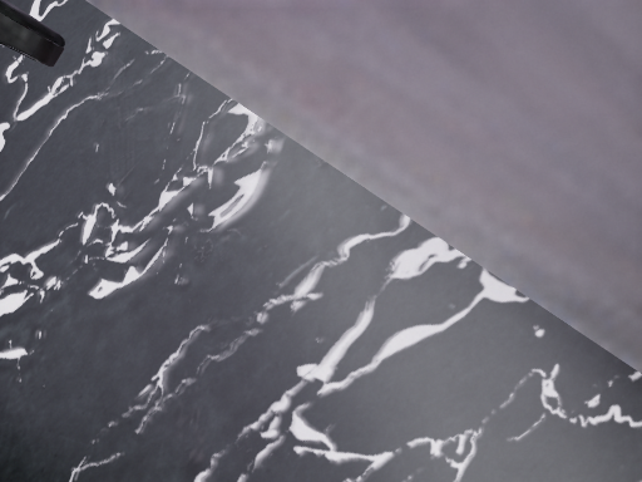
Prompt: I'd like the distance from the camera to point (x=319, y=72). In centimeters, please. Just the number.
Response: 32.4

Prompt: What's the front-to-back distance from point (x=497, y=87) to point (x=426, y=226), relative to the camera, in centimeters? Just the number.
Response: 9.1

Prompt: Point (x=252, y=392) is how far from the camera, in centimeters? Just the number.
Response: 60.4

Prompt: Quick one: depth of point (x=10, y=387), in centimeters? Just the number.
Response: 67.4

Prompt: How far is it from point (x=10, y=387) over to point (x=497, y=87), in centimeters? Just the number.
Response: 39.1

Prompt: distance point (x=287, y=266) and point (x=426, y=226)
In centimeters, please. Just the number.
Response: 21.6

